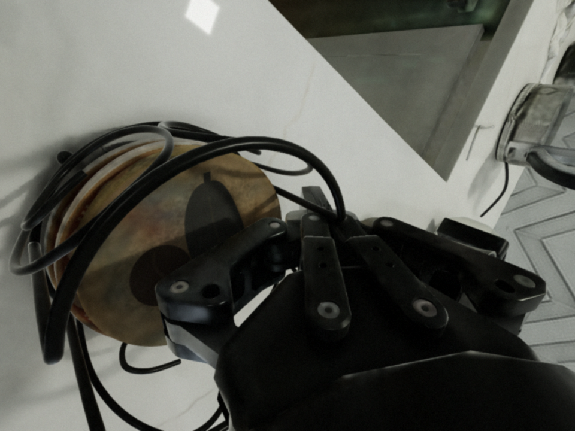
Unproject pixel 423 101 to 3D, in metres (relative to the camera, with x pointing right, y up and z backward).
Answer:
(0.237, 0.200, -0.507)

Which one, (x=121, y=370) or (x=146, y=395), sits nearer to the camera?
(x=121, y=370)

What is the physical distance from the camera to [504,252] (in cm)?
41.2

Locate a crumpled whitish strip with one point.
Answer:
[553, 57]

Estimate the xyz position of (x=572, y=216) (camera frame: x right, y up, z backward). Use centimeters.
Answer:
(79.5, -0.4, -82.8)

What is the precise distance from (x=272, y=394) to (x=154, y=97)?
0.13 m

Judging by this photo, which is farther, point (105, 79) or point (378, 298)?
point (105, 79)

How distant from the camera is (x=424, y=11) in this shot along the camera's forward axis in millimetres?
554

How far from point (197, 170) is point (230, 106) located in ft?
0.20

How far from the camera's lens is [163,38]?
0.12 m

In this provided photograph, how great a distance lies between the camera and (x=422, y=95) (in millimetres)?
510

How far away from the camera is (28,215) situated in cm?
8.9

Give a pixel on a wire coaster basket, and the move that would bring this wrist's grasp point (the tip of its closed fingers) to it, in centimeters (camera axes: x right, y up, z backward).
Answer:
[147, 182], offset (-4.3, -0.1, 11.2)

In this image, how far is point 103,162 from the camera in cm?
10.8

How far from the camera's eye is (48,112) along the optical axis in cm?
10.4

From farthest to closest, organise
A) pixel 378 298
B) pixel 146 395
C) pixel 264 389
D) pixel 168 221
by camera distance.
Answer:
pixel 146 395 → pixel 168 221 → pixel 378 298 → pixel 264 389

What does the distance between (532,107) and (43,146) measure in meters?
0.69

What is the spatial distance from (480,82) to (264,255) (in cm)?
49.3

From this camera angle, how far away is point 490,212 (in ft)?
2.61
